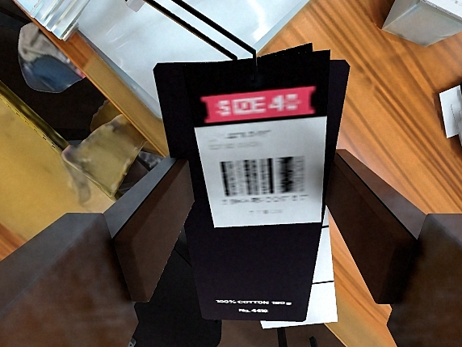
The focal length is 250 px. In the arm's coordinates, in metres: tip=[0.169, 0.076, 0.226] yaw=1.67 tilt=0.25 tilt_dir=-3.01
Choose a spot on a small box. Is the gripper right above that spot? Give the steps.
Small box: at (408, 10)
Going straight down, the gripper lands at: (258, 150)
Gap right in the image: about 0.093 m
Gap up in the image: about 0.088 m
Image right, in the arm's axes = (cos(yaw), sin(yaw)) = (cos(1.67), sin(1.67)) = (-0.099, 0.995)
Image up, in the arm's axes = (-sin(yaw), cos(yaw)) = (-0.995, -0.099)
Move = gap right * image right + gap up * image up = 0.093 * (-0.099, 0.995) + 0.088 * (-0.995, -0.099) = (-0.097, 0.084) m
Target = tip + move = (0.169, 0.076) + (-0.097, 0.084) = (0.072, 0.160) m
Length of the move = sqrt((-0.097)^2 + 0.084^2) = 0.128 m
Lined up (within 0.02 m)? 0.128 >= 0.02, so no
